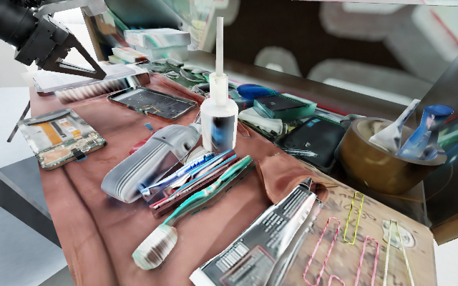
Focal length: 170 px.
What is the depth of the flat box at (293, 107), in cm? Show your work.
True size ≈ 12.5 cm
Endpoints: (257, 107), (315, 107)
Size in pixels = 315 - 257 = 58 px
Distance from the camera = focal length * true size / size in pixels = 170 * 12.5 / 58 = 36.6 cm
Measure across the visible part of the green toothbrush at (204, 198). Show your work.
True size ≈ 16.1 cm
Endpoints: (137, 266), (248, 155)
Size in pixels = sqrt((248 - 137)^2 + (266 - 155)^2) = 157 px
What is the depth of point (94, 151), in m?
0.243
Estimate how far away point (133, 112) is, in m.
0.332
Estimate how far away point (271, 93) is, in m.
0.391
